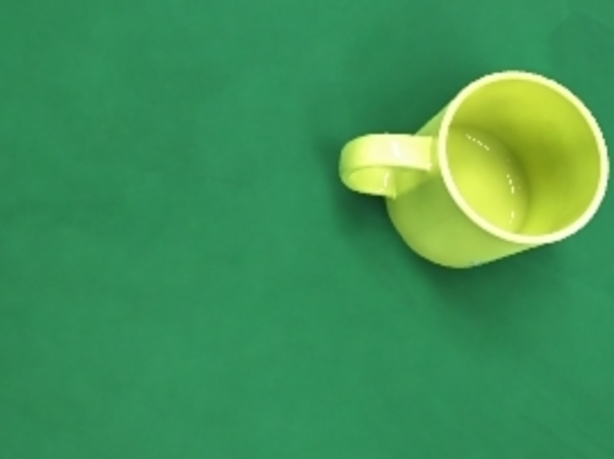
[request] What's the depth of the spot at pixel (192, 257) in this frame? (Unit: cm) Answer in JSON.
[reply] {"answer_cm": 49.3}
[request] Depth reading at the yellow cup at (535, 144)? (Unit: cm) Answer in JSON.
[reply] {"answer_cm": 50.5}
[request] What's the depth of the spot at pixel (601, 167) in this frame? (Unit: cm) Answer in JSON.
[reply] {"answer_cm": 44.9}
[request] Checking: how far is the spot at pixel (526, 269) from my camera right now? (Unit: cm) Answer in JSON.
[reply] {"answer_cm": 53.3}
